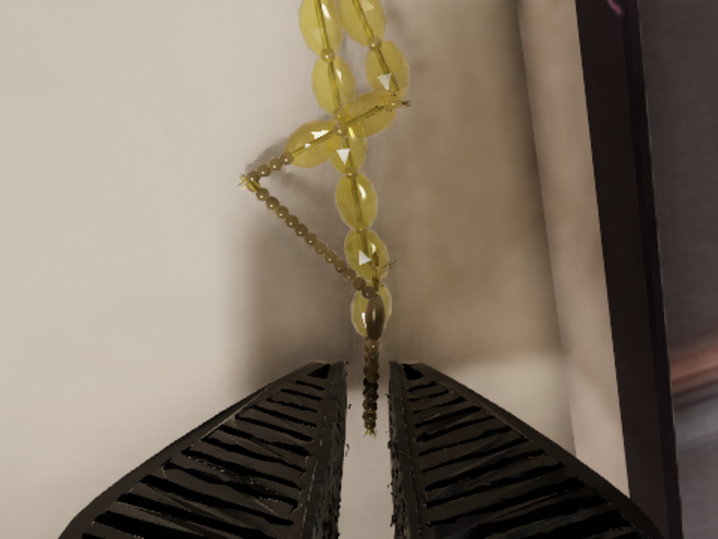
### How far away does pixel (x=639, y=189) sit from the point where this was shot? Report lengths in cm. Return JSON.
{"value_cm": 11.5}

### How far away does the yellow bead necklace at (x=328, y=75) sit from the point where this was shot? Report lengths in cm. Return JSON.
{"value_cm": 12.4}

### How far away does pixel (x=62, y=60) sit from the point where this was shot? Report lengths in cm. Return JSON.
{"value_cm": 12.4}

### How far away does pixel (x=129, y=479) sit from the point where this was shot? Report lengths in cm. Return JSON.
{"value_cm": 10.9}

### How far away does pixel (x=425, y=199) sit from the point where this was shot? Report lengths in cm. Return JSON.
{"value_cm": 14.1}

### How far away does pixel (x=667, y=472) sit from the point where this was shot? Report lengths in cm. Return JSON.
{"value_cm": 13.1}

